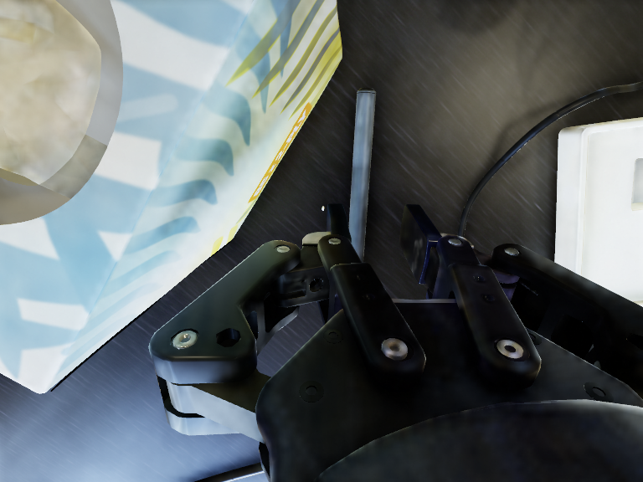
<question>Which one is less deep in the scene, the spot at pixel 342,12 or the spot at pixel 79,444?</question>
<answer>The spot at pixel 342,12</answer>
<question>Next, the distance between the stylus at 359,164 and the spot at pixel 79,444.</question>
<answer>0.271 m</answer>
<question>Is the distance from the camera to the spot at pixel 99,200 greater than the distance to the black cable at 571,106? True or false?</question>
<answer>False</answer>
<question>How far is the spot at pixel 465,357 located from the black cable at 571,106?</question>
<answer>0.130 m</answer>
<question>For the log: distance between the spot at pixel 356,281 and the spot at pixel 99,200?</question>
<answer>0.062 m</answer>
<question>The stylus at 359,164 or the spot at pixel 465,357, farther from camera?</question>
<answer>The stylus at 359,164</answer>
<question>What's the distance from my viewpoint to the spot at pixel 537,225?</question>
<answer>0.186 m</answer>
<question>dist the spot at pixel 619,100 to the spot at pixel 537,225?</question>
<answer>0.068 m</answer>
